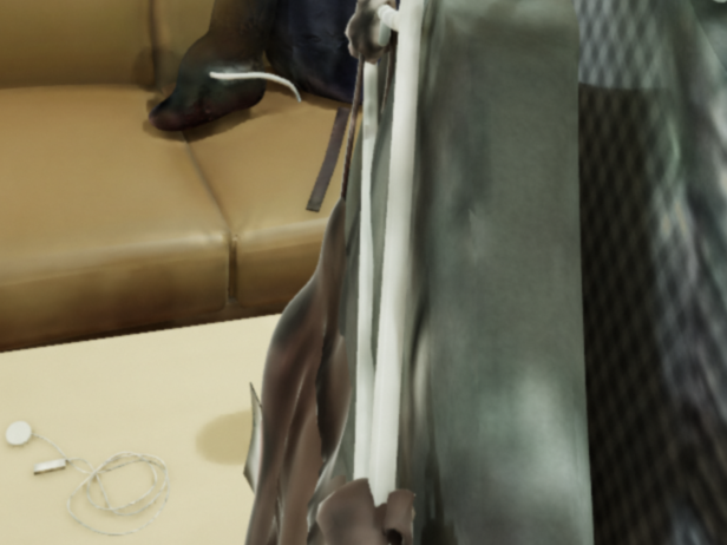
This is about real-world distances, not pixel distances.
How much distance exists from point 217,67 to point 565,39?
159.5 centimetres

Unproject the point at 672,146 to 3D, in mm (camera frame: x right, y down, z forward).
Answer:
(124, -50, 451)

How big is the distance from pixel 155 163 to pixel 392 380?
158.0 cm

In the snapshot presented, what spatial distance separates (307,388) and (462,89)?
29.8 cm

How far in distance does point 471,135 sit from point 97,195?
149.0 centimetres

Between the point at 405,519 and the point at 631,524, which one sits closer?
the point at 405,519

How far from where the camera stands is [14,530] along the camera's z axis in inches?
49.93

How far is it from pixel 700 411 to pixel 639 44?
0.535 feet

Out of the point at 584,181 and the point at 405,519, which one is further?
the point at 584,181

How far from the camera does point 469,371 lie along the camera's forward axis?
11.88 inches

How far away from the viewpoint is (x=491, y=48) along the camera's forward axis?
33.2cm

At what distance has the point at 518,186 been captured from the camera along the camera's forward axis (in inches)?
12.47

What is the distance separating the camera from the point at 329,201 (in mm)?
1798

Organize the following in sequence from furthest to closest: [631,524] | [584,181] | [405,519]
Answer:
[584,181], [631,524], [405,519]

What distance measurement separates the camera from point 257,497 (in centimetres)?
70.0

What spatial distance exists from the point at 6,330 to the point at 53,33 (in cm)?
59.0

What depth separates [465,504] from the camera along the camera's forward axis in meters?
0.29

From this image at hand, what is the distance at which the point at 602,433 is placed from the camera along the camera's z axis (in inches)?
20.95

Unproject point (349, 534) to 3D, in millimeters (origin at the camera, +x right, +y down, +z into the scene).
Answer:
(-3, 68, 291)

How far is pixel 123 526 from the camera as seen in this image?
1284mm

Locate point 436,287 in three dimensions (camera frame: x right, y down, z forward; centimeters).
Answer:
(2.1, 0.4, 32.4)

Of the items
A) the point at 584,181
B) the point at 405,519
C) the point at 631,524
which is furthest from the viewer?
the point at 584,181
